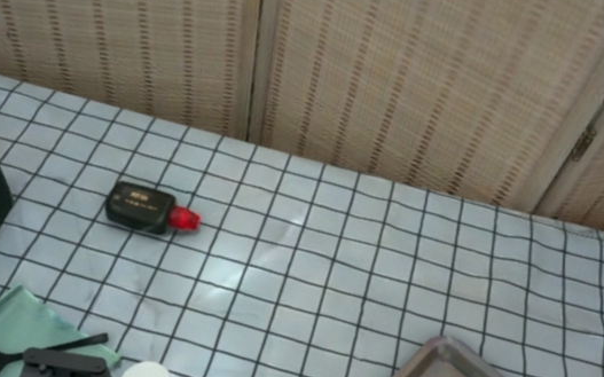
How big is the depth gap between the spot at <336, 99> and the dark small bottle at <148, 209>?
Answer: 24.7 centimetres
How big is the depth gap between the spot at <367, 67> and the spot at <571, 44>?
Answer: 20.0 centimetres
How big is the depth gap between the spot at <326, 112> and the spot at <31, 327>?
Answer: 36.2 centimetres
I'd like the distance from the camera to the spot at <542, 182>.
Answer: 88.0 centimetres
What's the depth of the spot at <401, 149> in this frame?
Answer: 101.0 centimetres
